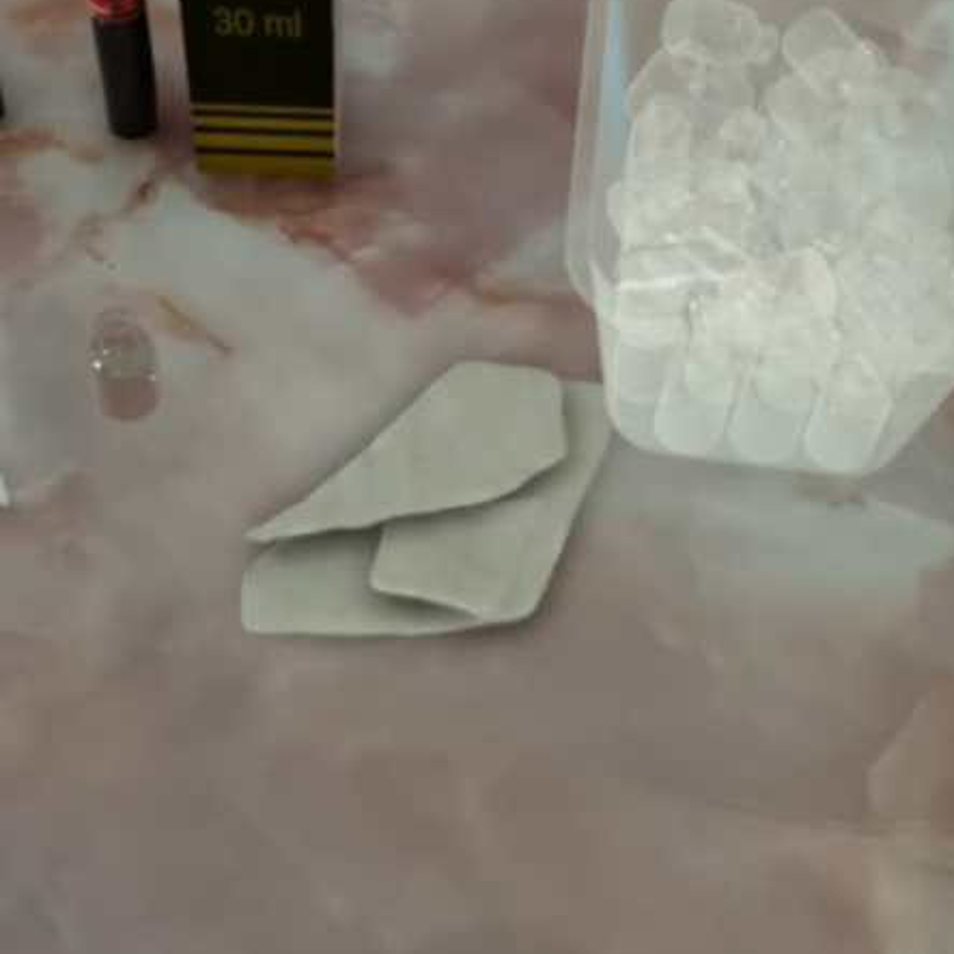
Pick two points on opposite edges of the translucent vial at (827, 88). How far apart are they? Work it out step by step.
Actual size ≈ 3.8 cm
Edge pixels: (775, 125), (880, 51)
Apparent size = √((880 - 775)² + (125 - 51)²) = 128 px
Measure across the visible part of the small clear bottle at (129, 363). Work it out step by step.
Actual size ≈ 2.0 cm
Edge pixels: (88, 370), (156, 359)
Apparent size = √((156 - 88)² + (370 - 359)²) = 69 px
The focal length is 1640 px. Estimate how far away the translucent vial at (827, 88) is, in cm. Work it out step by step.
Distance = focal length × actual size / apparent size = 1640 × 3.8 / 128 = 48.7 cm
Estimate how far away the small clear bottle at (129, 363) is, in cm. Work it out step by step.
Distance = focal length × actual size / apparent size = 1640 × 2.0 / 69 = 47.5 cm
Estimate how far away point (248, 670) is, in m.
0.448
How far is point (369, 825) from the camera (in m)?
0.422
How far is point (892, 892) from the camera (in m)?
0.415
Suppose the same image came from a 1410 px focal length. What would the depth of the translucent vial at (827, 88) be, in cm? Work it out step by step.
Distance = focal length × actual size / apparent size = 1410 × 3.8 / 128 = 41.9 cm
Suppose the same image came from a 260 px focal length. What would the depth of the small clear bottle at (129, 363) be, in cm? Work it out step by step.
Distance = focal length × actual size / apparent size = 260 × 2.0 / 69 = 7.5 cm
